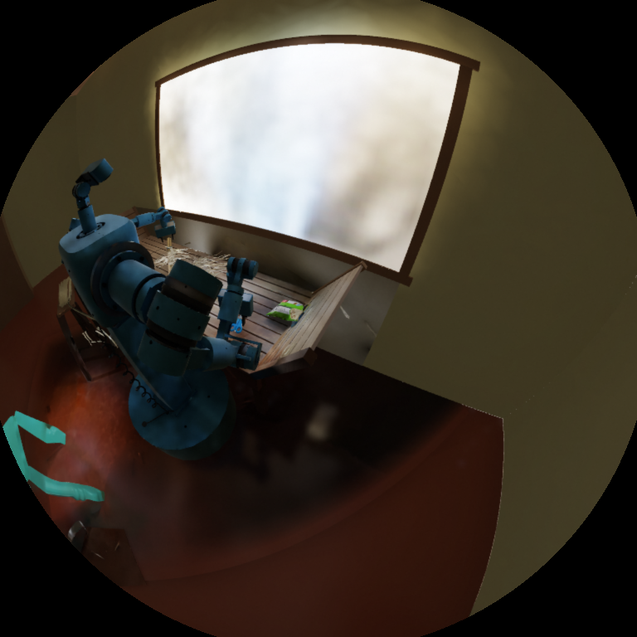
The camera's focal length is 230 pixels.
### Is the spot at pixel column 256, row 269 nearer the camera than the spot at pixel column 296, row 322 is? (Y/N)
Y.

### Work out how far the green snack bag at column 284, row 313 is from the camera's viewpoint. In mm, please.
1023

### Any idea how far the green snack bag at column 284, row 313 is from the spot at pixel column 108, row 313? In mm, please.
734

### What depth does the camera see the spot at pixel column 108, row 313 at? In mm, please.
361

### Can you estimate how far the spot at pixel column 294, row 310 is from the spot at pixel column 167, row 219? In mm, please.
963

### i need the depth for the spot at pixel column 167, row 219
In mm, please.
1067

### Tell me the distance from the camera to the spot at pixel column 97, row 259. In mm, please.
305

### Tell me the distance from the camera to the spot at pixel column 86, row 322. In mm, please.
997

